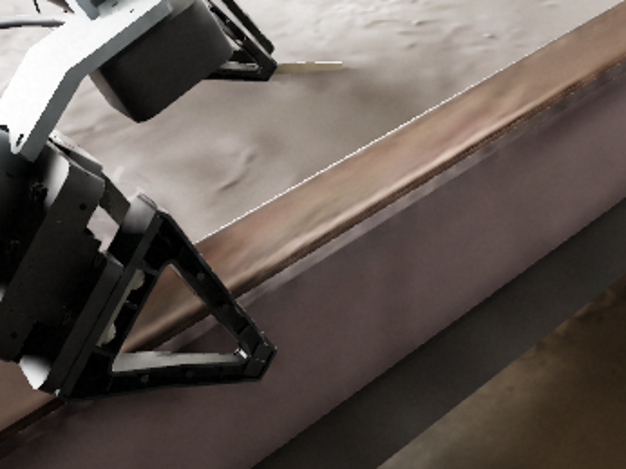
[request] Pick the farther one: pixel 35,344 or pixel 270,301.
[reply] pixel 270,301
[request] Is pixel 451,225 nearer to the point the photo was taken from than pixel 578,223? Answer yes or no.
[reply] Yes
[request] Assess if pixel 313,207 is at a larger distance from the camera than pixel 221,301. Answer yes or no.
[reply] Yes
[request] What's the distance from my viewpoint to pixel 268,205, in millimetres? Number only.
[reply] 460
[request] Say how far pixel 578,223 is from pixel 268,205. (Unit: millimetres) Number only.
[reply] 191
